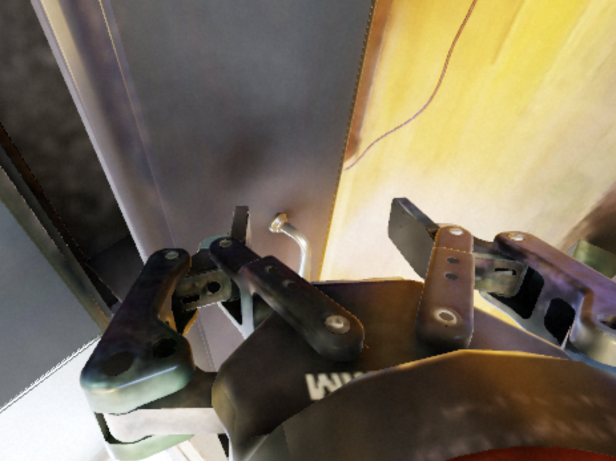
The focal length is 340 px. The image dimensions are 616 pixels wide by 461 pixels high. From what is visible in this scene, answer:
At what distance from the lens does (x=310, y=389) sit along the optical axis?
7.0cm

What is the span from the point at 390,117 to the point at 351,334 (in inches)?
33.68

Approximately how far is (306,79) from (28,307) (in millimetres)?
436

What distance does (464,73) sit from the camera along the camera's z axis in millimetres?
711

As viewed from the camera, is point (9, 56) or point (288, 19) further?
point (9, 56)

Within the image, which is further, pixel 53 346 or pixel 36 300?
pixel 53 346

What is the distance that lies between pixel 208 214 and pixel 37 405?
58.17 inches

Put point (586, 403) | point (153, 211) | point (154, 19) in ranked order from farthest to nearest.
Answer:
point (153, 211)
point (154, 19)
point (586, 403)

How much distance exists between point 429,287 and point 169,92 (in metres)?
0.12

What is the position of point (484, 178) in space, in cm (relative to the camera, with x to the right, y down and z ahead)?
(38.7, -11.6, 80.5)

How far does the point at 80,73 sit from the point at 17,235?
34.0 centimetres

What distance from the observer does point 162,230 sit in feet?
0.53

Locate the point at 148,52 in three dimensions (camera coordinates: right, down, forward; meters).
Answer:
(-0.056, -0.062, 0.112)

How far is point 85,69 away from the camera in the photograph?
0.330ft

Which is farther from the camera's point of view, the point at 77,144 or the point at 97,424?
the point at 77,144

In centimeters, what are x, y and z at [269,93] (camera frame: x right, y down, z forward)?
(-2.1, -7.2, 17.5)

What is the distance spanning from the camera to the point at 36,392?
1088mm

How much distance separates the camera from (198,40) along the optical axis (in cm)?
12.6

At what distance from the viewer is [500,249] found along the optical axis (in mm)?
127

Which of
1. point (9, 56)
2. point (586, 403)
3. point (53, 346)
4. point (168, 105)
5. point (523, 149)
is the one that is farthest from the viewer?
point (523, 149)

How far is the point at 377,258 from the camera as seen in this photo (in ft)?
3.82

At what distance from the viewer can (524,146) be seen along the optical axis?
0.72 meters

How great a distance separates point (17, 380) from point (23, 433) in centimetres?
111.2
